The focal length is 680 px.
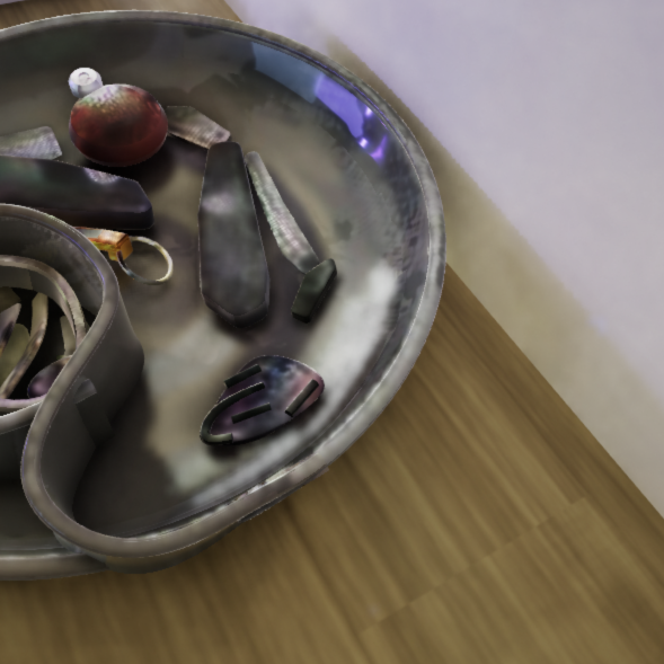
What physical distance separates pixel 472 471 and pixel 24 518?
16.3 cm

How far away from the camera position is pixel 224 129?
0.345 m

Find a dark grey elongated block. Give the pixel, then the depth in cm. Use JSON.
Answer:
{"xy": [240, 238], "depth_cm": 29.9}

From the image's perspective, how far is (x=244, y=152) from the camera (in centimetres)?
34.5

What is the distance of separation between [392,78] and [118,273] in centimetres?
15.2

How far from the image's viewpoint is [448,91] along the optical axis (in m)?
0.282

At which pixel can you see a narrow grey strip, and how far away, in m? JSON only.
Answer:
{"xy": [306, 262], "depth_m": 0.305}

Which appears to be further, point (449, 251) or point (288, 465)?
point (449, 251)

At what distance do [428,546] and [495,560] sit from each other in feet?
0.080

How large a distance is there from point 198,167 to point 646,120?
0.210 m

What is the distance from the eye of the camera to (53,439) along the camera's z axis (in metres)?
0.216

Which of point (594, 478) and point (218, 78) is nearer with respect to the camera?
point (594, 478)

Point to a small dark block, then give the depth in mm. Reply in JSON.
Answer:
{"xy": [316, 284], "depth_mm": 292}

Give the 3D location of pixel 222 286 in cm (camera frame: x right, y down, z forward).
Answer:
(-4.6, -1.9, 28.5)

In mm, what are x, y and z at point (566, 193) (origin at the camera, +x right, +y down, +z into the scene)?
(83, -49, 244)

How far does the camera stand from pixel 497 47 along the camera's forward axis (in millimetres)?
247

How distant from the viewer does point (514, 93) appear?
0.248 metres

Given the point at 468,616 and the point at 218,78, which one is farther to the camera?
the point at 218,78

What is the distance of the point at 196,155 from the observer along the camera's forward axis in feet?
1.127

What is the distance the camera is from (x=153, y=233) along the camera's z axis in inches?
12.58
